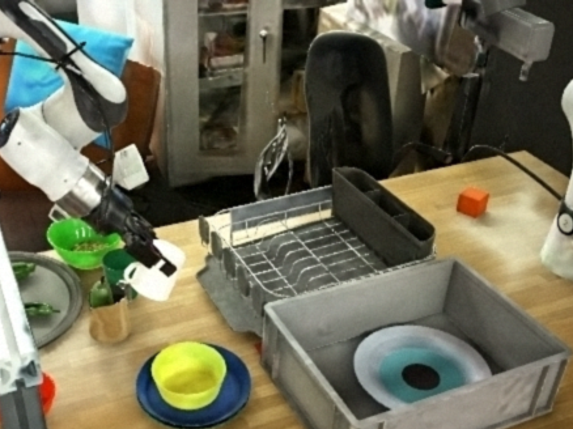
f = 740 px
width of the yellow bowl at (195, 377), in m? That'd be about 0.12 m.
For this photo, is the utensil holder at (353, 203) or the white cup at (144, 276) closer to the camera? The white cup is closer.
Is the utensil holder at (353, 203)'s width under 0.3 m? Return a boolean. True
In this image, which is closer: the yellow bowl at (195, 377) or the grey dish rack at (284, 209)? The nearer one is the yellow bowl.
